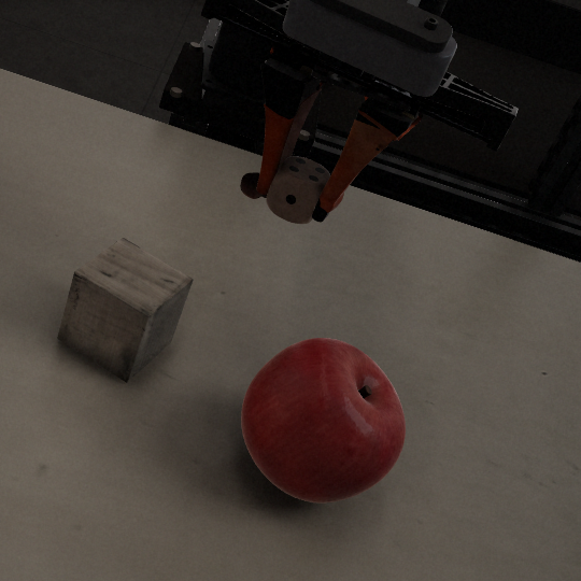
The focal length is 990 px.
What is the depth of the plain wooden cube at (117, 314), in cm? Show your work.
Physical size ≈ 6.7 cm
Edges: (90, 360), (153, 255)
Size in pixels = √((153 - 90)² + (360 - 255)²) = 122 px
Depth = focal length × physical size / size in pixels = 990 × 6.7 / 122 = 54.4 cm
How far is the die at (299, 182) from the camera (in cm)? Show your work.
Physical size ≈ 3.6 cm
Edges: (284, 219), (309, 159)
Size in pixels = √((309 - 284)² + (219 - 159)²) = 65 px
Depth = focal length × physical size / size in pixels = 990 × 3.6 / 65 = 54.8 cm
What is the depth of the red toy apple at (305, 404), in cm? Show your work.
Physical size ≈ 7.8 cm
Edges: (265, 364), (380, 480)
Size in pixels = √((380 - 265)² + (480 - 364)²) = 163 px
Depth = focal length × physical size / size in pixels = 990 × 7.8 / 163 = 47.4 cm
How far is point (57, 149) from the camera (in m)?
0.702
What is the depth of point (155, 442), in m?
0.509
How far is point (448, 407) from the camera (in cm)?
59.8
